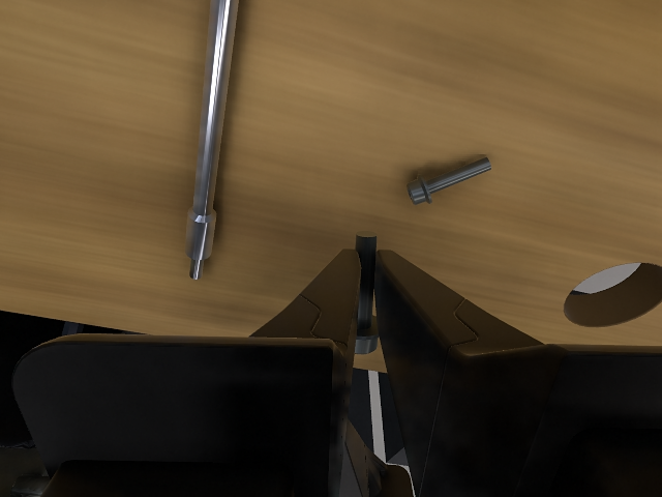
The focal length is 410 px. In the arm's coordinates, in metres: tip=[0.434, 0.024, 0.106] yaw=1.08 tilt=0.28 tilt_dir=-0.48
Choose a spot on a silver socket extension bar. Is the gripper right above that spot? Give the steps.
Silver socket extension bar: pixel (226, 31)
Spot straight below the gripper: (353, 145)
Error right in the picture ≈ -0.042 m
Error up in the picture ≈ 0.042 m
Picture right, in the arm's axes = (cos(yaw), sin(yaw)) = (cos(1.08), sin(1.08)) = (0.471, 0.882)
Picture up, in the arm's axes = (-sin(yaw), cos(yaw)) = (-0.882, 0.471)
Move = error right × picture right + error up × picture up = -0.042 × (0.471, 0.882) + 0.042 × (-0.882, 0.471) = (-0.057, -0.017) m
Target = tip + move = (0.434, 0.024) + (-0.057, -0.017) = (0.377, 0.007) m
Length of the move = √((-0.057)² + (-0.017)²) = 0.059 m
Lined up (within 0.02 m)? 0.059 ≥ 0.02, so no
